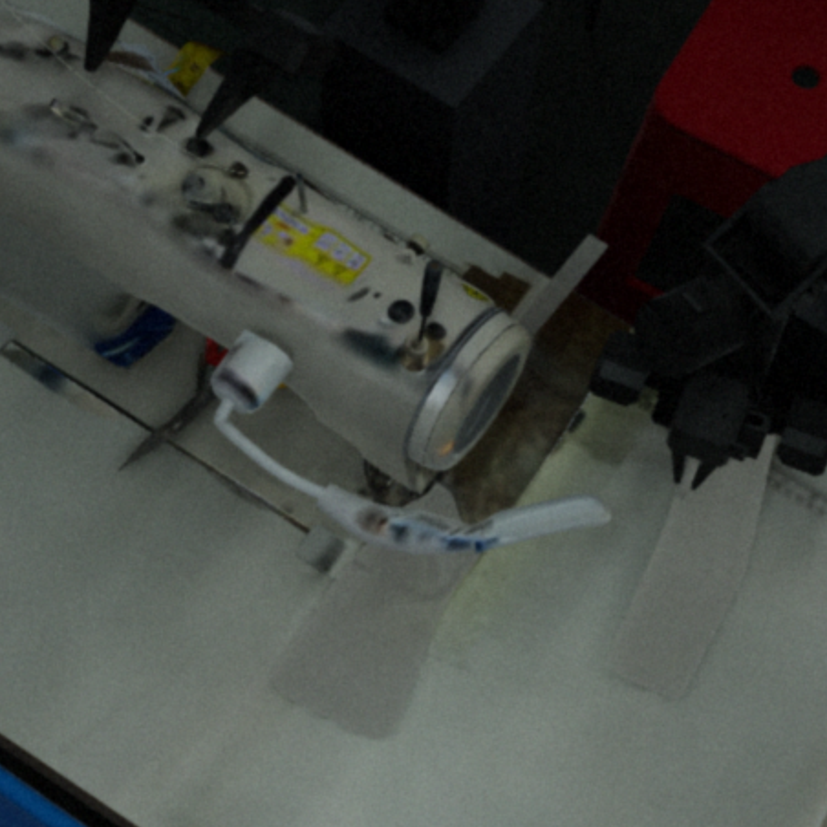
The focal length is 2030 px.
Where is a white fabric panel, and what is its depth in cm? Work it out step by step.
Position in the image: (672, 652)
Opposite edges: (658, 541), (744, 575)
Size in the image = sqrt((744 - 658)^2 + (575 - 541)^2) = 92 px
Actual size ≈ 7.2 cm
Depth = focal length * actual size / size in the image = 2030 * 7.2 / 92 = 158.9 cm
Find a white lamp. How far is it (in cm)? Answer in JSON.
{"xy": [233, 375], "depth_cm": 134.2}
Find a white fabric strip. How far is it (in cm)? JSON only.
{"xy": [538, 317], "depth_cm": 165.0}
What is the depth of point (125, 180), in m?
1.388
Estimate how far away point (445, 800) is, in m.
1.454
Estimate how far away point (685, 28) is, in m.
2.778
